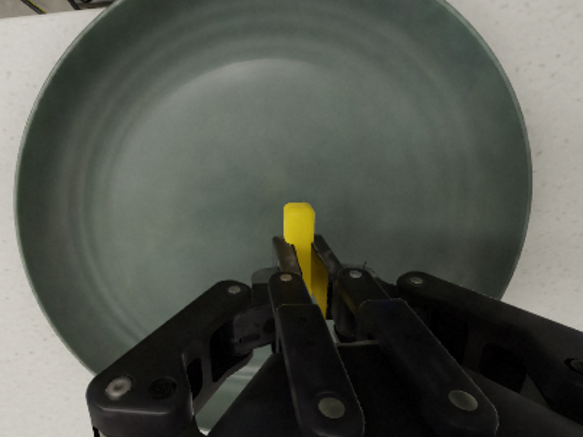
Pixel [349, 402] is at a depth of 74 mm.
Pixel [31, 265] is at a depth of 166 mm.
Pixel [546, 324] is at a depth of 109 mm.
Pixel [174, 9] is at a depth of 157 mm.
